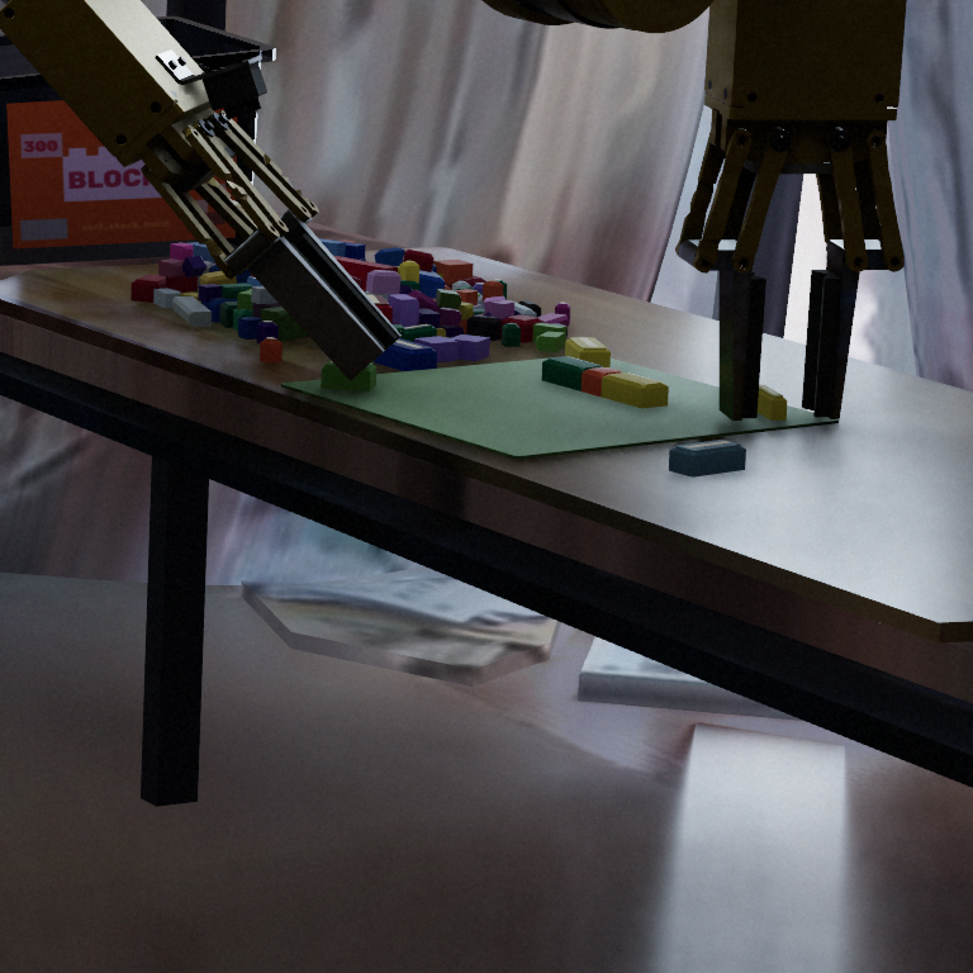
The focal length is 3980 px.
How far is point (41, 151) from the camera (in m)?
2.291
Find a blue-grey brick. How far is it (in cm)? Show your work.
Position in the image: (689, 459)
Opposite edges: (669, 463), (746, 453)
Apparent span = sqrt((746 - 669)^2 + (463 - 453)^2) = 78 px
Real span: about 3.6 cm
Depth = focal length * real span / apparent span = 3980 * 3.6 / 78 = 183.7 cm
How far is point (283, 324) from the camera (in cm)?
204.9
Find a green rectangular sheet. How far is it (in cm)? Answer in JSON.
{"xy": [561, 408], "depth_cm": 189.6}
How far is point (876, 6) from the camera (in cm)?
182.4
